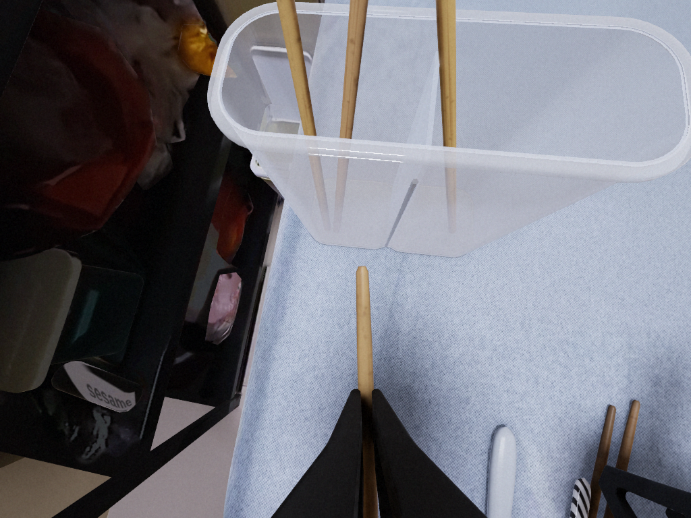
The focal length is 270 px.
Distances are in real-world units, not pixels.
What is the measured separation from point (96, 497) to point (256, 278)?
0.648 meters

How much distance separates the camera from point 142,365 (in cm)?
56.7

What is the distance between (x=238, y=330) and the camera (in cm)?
96.0

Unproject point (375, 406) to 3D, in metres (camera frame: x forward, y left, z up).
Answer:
(0.083, -0.009, -0.046)

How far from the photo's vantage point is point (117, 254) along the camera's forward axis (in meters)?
0.617

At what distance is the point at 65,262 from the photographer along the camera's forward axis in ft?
1.373

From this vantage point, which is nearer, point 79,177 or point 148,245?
point 79,177

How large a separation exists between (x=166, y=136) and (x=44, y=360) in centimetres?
45.8

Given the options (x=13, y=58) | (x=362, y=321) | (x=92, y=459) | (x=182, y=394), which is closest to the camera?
(x=362, y=321)

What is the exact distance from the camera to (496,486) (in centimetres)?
19.2

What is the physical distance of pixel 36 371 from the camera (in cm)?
39.0

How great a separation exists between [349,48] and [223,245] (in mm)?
887

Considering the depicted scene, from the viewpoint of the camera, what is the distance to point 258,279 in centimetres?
102.0

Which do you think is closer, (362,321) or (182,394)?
(362,321)

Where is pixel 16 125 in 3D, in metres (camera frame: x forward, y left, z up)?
(0.405, 0.497, 0.202)

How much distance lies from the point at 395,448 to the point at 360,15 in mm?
131

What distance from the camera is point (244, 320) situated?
96.6cm
